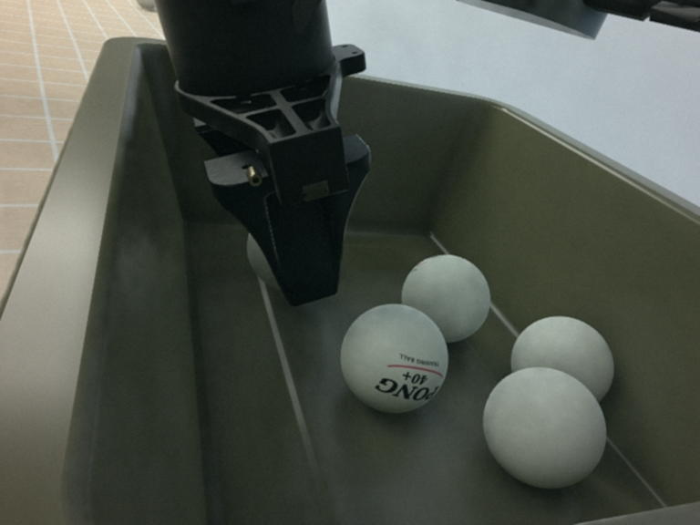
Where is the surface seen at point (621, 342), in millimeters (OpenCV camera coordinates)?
(115, 34, 227)

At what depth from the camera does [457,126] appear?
341mm

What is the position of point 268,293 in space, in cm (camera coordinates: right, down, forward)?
(-3.9, 1.5, 25.4)

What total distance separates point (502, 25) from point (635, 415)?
450 mm

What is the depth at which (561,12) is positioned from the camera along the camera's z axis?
134 millimetres

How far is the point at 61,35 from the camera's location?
0.63 metres

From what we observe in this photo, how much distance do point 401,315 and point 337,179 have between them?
0.06m

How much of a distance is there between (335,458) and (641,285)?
14.8cm

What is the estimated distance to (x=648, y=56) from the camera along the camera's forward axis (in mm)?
416

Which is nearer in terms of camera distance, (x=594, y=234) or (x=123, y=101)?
(x=123, y=101)

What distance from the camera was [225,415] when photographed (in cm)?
18.9

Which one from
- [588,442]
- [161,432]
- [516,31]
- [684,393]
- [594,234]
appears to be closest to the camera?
[161,432]

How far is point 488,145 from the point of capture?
336 mm

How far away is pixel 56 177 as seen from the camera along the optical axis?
0.403 feet

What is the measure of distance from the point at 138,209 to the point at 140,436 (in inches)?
2.87

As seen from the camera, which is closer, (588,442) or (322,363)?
(588,442)

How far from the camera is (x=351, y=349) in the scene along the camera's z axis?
0.19 m

